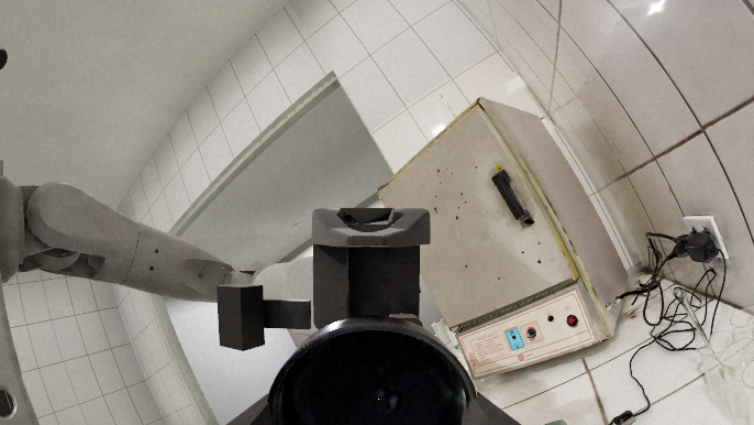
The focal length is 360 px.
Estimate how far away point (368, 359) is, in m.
0.112
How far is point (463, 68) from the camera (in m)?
1.155
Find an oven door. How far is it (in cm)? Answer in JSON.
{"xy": [490, 208], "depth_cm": 67.1}
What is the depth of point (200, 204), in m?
1.786
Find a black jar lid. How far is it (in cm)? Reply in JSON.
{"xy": [386, 403], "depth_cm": 11.2}
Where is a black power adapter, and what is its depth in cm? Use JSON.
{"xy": [702, 246], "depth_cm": 36.7}
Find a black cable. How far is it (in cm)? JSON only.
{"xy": [620, 421], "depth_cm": 33.1}
